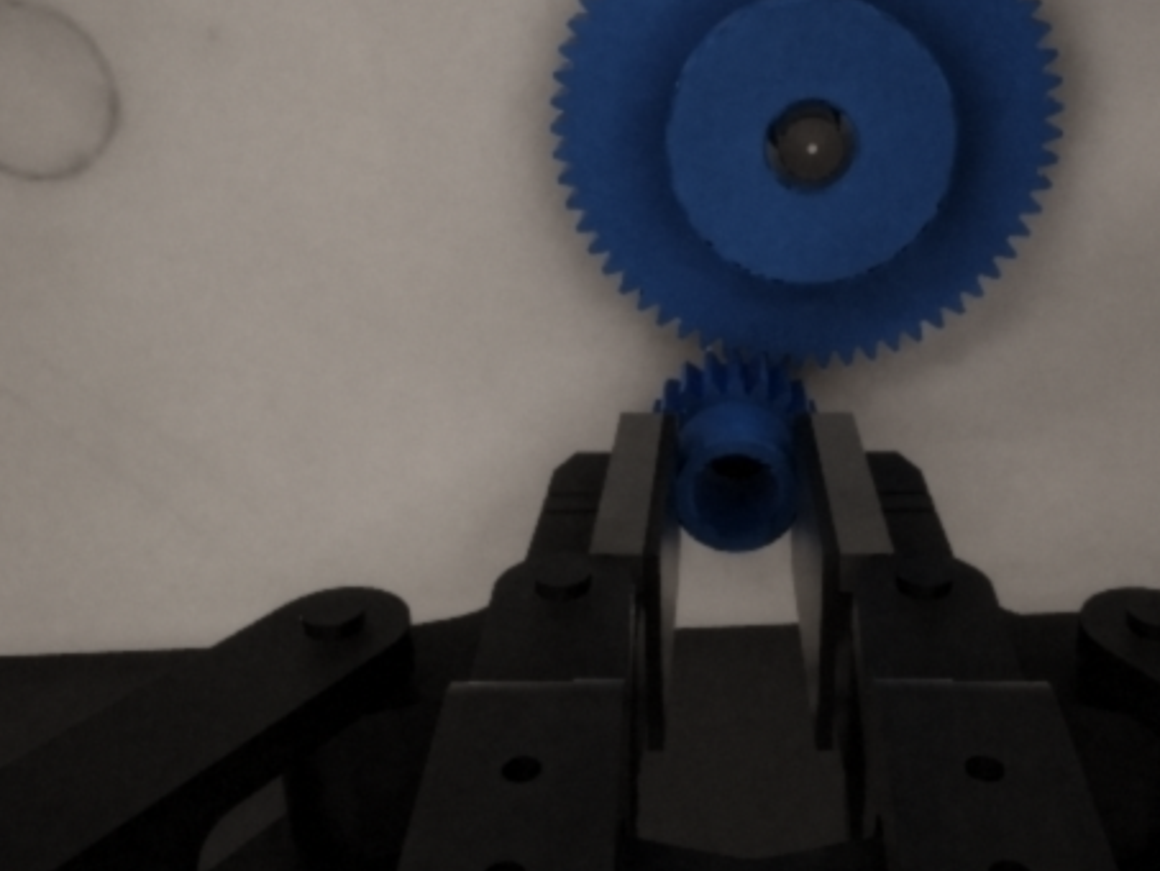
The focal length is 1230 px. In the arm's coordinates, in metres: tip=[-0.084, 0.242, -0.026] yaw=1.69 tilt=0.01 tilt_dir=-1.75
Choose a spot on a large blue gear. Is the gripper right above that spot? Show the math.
Large blue gear: at (925, 19)
Going straight down, the gripper lands at: (736, 462)
Offset right in the image ≈ 0.023 m
Offset up in the image ≈ 0.054 m
Image right, in the arm's axes = (cos(yaw), sin(yaw)) = (cos(1.69), sin(1.69)) = (-0.119, 0.993)
Image up, in the arm's axes = (-sin(yaw), cos(yaw)) = (-0.993, -0.119)
Move = offset right × image right + offset up × image up = 0.023 × (-0.119, 0.993) + 0.054 × (-0.993, -0.119) = (-0.056, 0.016) m
New position = tip + move = (-0.084, 0.242) + (-0.056, 0.016) = (-0.140, 0.258) m
Distance to move = √((-0.056)² + 0.016²) = 0.058 m
Lined up (within 0.02 m)? 0.058 ≥ 0.02, so no
